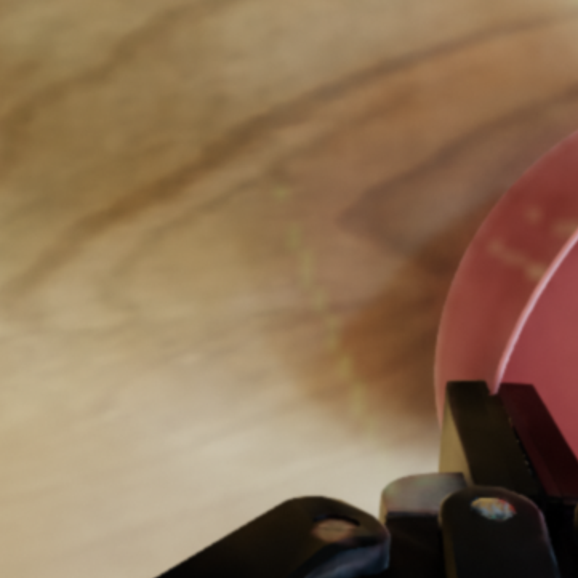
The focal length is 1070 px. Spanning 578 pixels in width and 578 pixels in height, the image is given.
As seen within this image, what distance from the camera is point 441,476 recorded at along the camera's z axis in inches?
5.58

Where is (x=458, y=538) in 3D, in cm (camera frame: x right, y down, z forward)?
(1.8, 2.7, 11.6)

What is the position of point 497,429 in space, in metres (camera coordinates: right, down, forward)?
(0.029, 0.019, 0.149)

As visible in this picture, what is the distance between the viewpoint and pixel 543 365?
21.6 centimetres

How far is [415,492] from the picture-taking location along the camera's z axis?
137 millimetres

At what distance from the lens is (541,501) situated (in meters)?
0.134

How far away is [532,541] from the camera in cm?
11.6

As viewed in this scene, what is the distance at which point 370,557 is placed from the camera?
4.51 inches

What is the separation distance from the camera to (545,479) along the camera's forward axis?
0.136m

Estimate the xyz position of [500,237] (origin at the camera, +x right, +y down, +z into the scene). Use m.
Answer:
(0.036, -0.009, 0.182)

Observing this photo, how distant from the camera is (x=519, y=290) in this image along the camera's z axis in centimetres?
16.2

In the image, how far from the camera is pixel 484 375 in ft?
0.542
